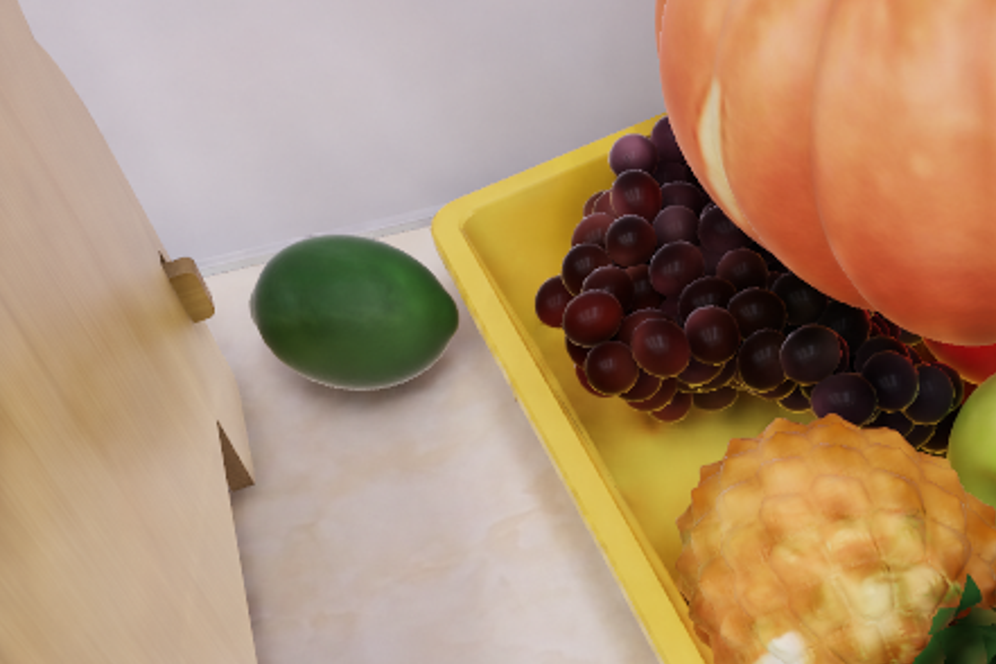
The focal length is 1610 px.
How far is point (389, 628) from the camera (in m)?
0.59
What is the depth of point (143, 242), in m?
0.59
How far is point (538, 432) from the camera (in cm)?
55.3
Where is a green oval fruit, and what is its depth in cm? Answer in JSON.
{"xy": [328, 292], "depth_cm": 62.3}
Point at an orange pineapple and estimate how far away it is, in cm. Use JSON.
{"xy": [913, 570], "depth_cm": 45.6}
